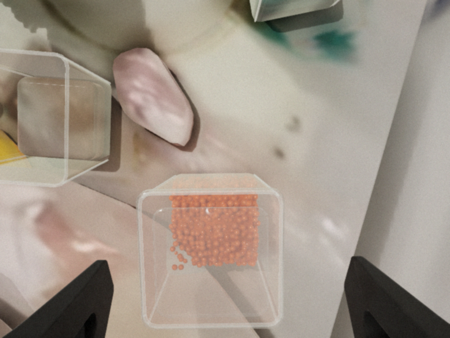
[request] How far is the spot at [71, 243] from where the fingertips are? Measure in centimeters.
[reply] approx 9.1 cm
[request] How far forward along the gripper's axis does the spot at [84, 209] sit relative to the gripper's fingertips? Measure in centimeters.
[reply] The spot at [84, 209]: 5.2 cm.
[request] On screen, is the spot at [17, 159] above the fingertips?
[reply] Yes.
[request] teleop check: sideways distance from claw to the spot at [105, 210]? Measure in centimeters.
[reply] 5.8 cm to the left, more or less.
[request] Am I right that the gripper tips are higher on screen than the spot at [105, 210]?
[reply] No.
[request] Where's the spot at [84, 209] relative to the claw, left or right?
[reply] Confirmed: left.
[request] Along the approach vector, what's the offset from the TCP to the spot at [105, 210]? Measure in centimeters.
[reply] Close to 5.3 cm.
